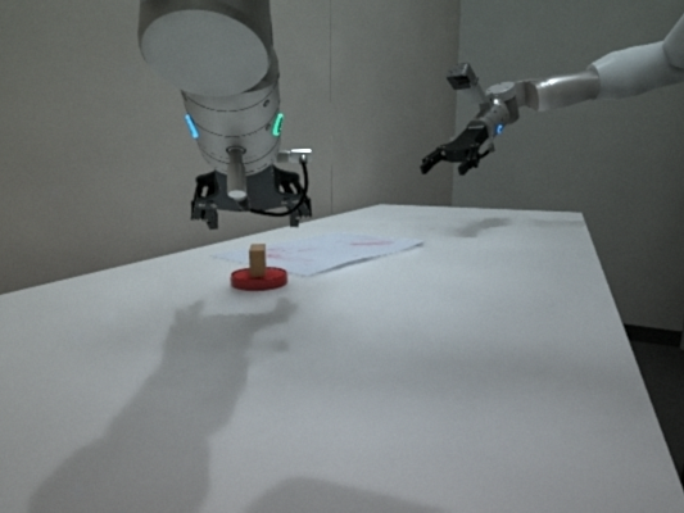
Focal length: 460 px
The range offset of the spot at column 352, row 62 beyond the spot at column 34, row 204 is 0.740 m.
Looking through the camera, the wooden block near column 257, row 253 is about 0.499 m away.
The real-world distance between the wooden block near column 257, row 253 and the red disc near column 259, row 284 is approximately 0.033 m.
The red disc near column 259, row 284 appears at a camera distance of 0.496 m.
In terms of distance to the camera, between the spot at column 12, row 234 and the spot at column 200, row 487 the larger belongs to the spot at column 12, row 234.
